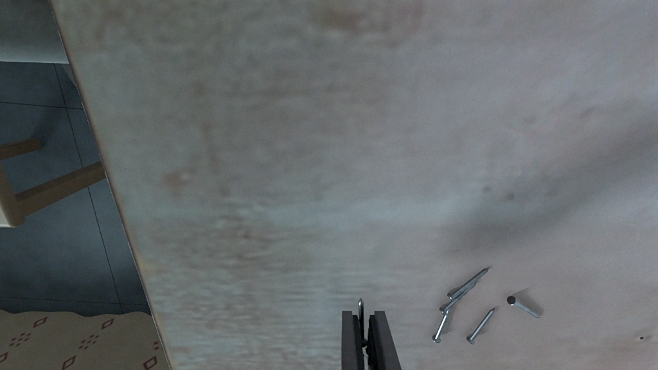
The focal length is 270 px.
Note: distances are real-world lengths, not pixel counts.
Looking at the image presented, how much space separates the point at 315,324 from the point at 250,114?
111mm

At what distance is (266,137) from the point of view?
10.6cm

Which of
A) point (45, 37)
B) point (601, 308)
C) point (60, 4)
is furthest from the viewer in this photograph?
point (45, 37)

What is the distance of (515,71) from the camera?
0.097 metres

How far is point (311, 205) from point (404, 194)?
0.131ft

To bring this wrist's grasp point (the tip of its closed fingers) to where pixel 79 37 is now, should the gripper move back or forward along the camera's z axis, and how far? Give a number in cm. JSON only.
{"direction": "back", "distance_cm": 2.1}

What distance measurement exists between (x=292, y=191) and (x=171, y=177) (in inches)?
1.96

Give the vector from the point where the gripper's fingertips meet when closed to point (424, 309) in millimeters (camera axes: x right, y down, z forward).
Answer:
(36, 3, 28)

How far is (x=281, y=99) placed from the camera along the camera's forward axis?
0.329 feet

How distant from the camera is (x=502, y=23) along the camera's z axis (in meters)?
0.091

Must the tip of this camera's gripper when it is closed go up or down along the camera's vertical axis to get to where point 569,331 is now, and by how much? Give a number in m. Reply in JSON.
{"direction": "down", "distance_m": 0.018}

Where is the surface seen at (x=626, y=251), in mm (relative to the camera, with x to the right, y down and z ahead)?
(140, 31, 128)

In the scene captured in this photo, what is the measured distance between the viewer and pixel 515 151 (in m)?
0.109

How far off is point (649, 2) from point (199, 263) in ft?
0.646

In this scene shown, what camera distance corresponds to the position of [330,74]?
97mm

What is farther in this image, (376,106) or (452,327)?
(452,327)

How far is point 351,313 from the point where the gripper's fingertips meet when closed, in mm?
13

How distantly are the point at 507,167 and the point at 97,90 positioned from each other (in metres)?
0.160

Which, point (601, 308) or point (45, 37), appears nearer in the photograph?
point (601, 308)

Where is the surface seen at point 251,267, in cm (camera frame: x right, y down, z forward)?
(-3.7, 3.9, 13.0)

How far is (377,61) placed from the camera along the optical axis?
9.6 cm

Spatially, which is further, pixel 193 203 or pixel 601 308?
pixel 601 308

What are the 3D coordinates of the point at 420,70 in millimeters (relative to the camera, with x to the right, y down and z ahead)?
(33, -41, 97)

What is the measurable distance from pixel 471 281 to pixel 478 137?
7.1cm

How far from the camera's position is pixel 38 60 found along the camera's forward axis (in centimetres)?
24.6

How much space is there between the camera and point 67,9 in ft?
0.291

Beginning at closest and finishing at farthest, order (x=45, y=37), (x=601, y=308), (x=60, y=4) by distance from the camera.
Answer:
(x=60, y=4) < (x=601, y=308) < (x=45, y=37)
